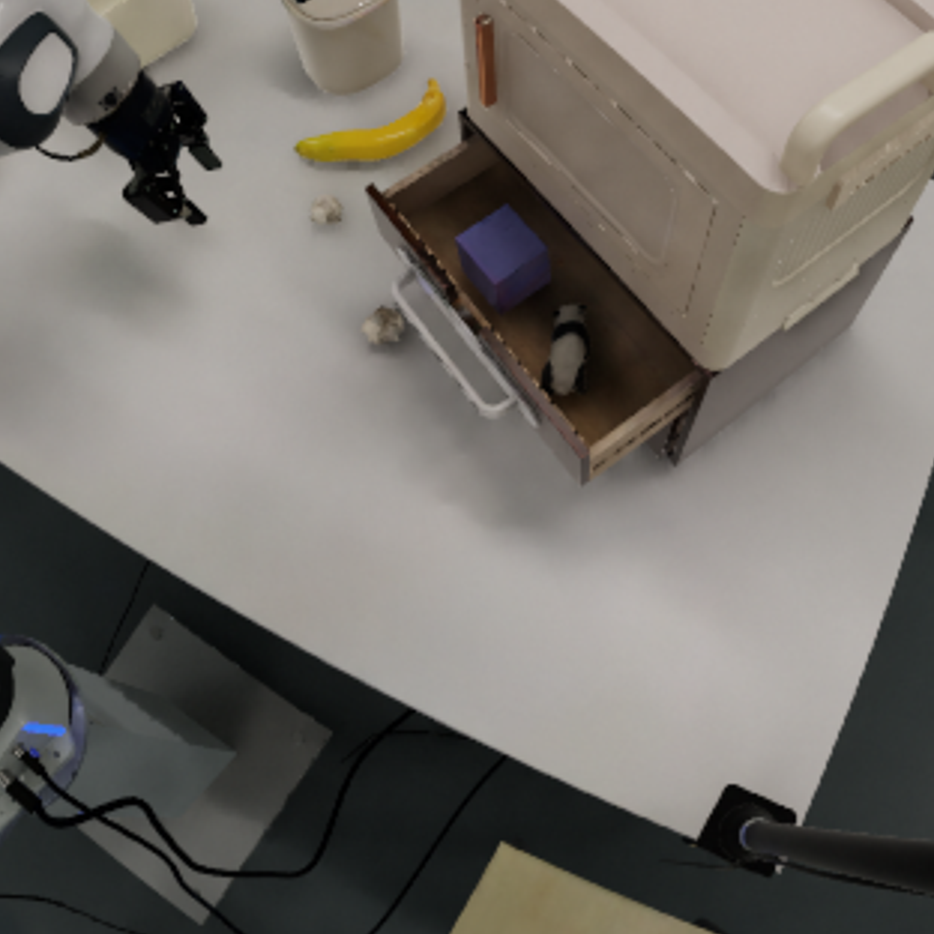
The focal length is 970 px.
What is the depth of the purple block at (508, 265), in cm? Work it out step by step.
True size ≈ 8.0 cm
Edges: (479, 222), (529, 294)
Size in pixels = √((529 − 479)² + (294 − 222)²) = 88 px
Depth = focal length × true size ÷ size in pixels = 970 × 8.0 ÷ 88 = 88.2 cm
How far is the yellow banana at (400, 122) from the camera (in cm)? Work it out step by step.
True size ≈ 16.3 cm
Edges: (321, 161), (445, 100)
Size in pixels = √((445 − 321)² + (161 − 100)²) = 138 px
Depth = focal length × true size ÷ size in pixels = 970 × 16.3 ÷ 138 = 114.6 cm
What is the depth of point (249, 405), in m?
0.98
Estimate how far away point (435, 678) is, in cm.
86.0
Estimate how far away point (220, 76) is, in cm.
117.8
